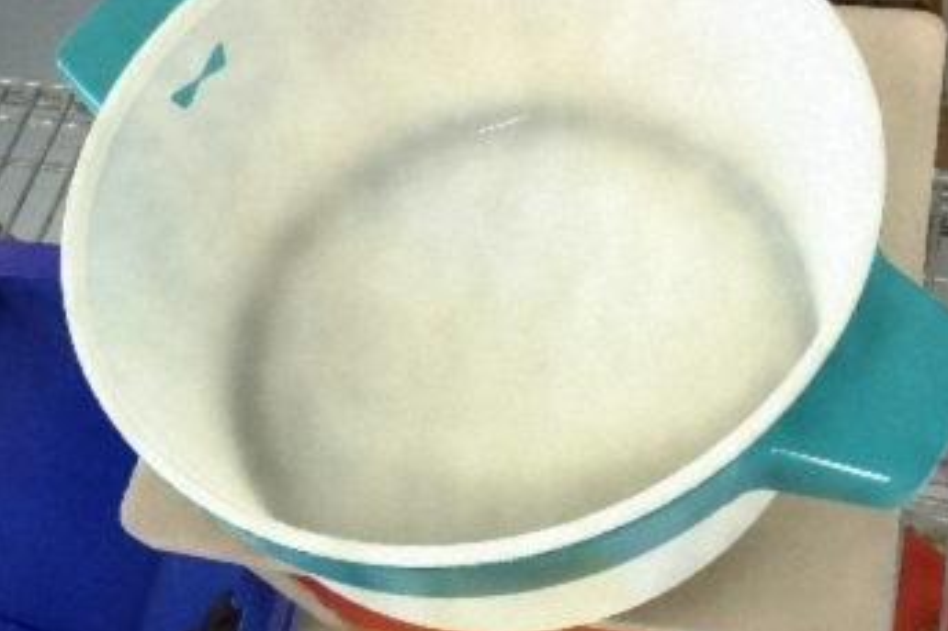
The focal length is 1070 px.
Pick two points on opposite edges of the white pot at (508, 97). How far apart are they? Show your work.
Real size ≈ 12.4 cm
Edge pixels: (96, 394), (875, 104)
Size in the image = √((875 − 96)² + (394 − 104)²) = 831 px
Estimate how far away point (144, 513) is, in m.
0.21
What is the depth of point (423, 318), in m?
0.22
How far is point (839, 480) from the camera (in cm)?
14.2
